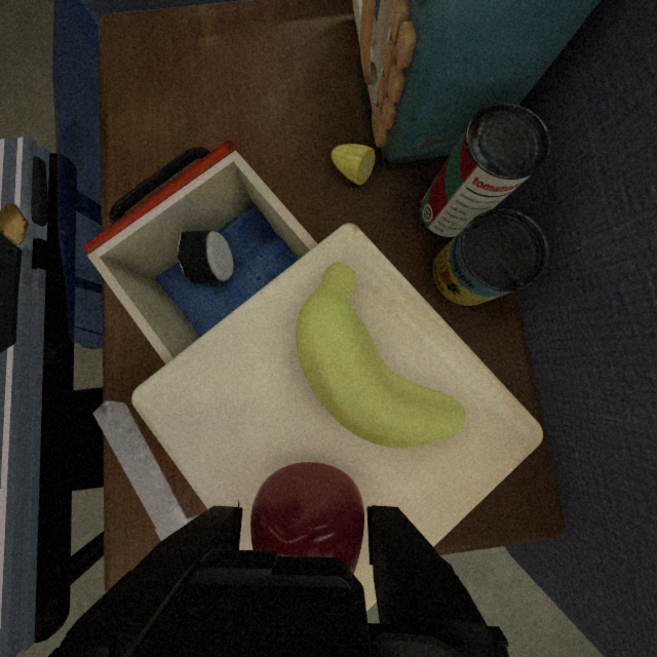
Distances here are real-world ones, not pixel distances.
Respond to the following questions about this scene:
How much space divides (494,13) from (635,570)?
1.195ft

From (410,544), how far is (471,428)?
69 millimetres

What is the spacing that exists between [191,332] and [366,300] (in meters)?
0.137

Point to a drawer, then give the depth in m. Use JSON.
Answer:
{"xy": [217, 201], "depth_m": 0.166}

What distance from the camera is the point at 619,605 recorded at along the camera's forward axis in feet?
0.581

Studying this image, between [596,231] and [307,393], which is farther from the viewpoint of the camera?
[596,231]

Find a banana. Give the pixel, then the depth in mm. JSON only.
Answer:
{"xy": [347, 394], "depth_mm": 88}

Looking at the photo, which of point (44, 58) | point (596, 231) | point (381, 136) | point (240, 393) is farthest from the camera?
point (44, 58)

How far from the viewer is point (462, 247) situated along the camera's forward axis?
17.8 cm

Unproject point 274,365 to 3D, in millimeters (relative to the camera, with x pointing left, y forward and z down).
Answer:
(27, 120, 19)

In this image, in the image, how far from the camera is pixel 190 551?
0.214 feet

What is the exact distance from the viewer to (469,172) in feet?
0.541

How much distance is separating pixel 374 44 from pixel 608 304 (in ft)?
0.953

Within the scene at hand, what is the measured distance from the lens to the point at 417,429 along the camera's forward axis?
0.298 feet

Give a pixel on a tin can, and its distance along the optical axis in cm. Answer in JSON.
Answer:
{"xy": [497, 270], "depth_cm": 18.1}

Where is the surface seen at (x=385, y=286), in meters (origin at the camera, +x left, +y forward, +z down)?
(-0.030, 0.125, -0.022)

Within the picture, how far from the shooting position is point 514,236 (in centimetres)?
18.4

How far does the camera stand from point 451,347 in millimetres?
122

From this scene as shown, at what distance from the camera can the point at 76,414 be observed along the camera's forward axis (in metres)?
0.396

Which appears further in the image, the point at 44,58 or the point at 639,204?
the point at 44,58
